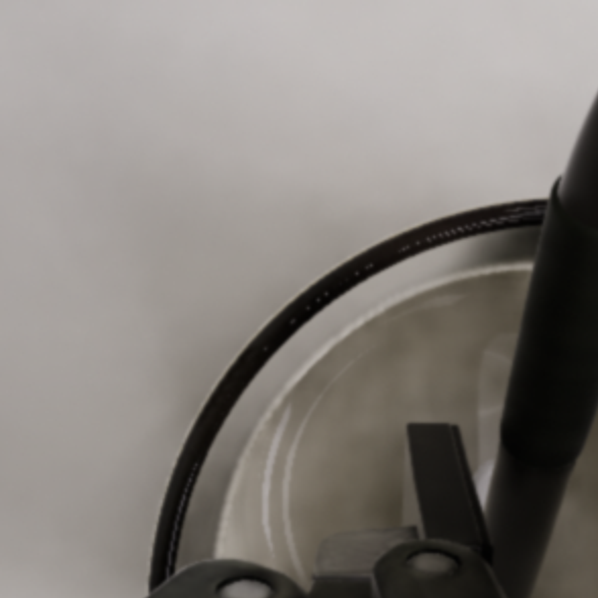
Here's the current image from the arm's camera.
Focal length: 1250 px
**The spot at pixel column 330, row 517: nearer than 3 centimetres to the end effector's fingertips? Reply YES or NO.**
NO

**Which is closer to your fingertips, the spot at pixel column 94, row 159 or the spot at pixel column 491, row 397? Answer in a sentence.**
If you compare the spot at pixel column 94, row 159 and the spot at pixel column 491, row 397, the one nearest the gripper jaws is the spot at pixel column 491, row 397.

